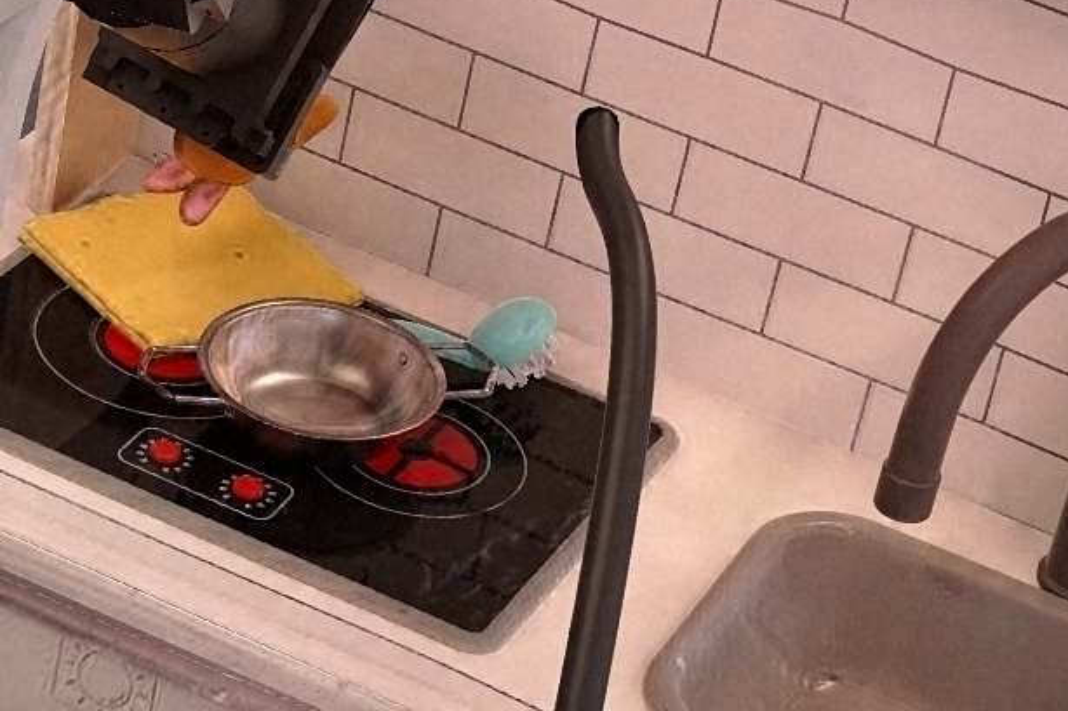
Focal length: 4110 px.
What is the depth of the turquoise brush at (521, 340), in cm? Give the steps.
Real size ≈ 3.5 cm
Edges: (497, 305), (545, 374)
Size in the image = √((545 − 497)² + (374 − 305)²) = 84 px
Distance from the camera = focal length × real size / size in the image = 4110 × 3.5 / 84 = 171.2 cm
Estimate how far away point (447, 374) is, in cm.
169.1
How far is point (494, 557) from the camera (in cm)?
158.7
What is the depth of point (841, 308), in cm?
168.6
